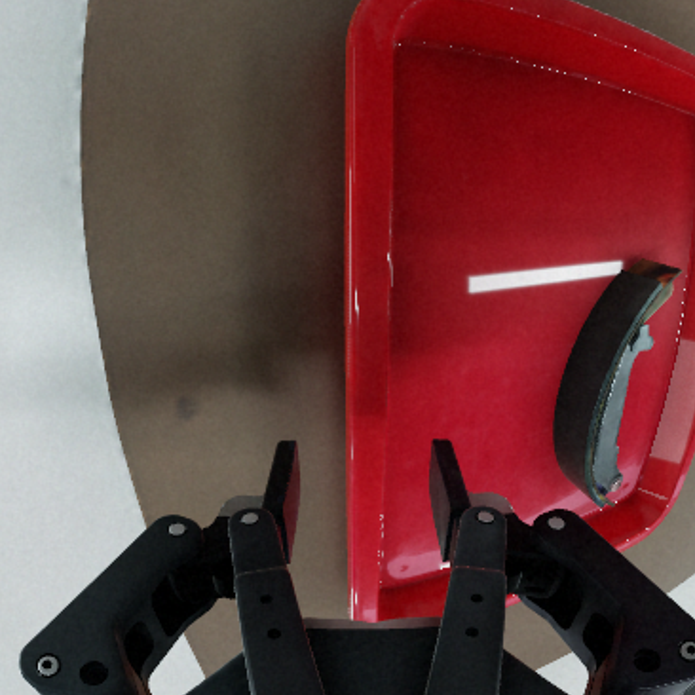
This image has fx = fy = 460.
Q1. Straight-line distance, point 147,76 to point 477,602?
[a] 108 millimetres [b] 546 millimetres [c] 185 millimetres [d] 318 millimetres
A1. [c]

Q2. what depth is point 147,76 at
[a] 71 millimetres [b] 136 millimetres [c] 261 millimetres
A2. [b]

Q3. closer one? point 477,602 / point 443,19
[a] point 443,19 [b] point 477,602
A3. [b]

Q4. Depth difference? point 608,232 vs. point 130,171.
[a] 65 millimetres [b] 31 millimetres
A4. [a]

Q5. For this image, determine the depth of point 445,430.
[a] 137 millimetres [b] 223 millimetres [c] 84 millimetres
A5. [b]

Q6. Work out how far point 319,492 is from the camera's viewpoint.
[a] 220 millimetres [b] 324 millimetres
A6. [a]

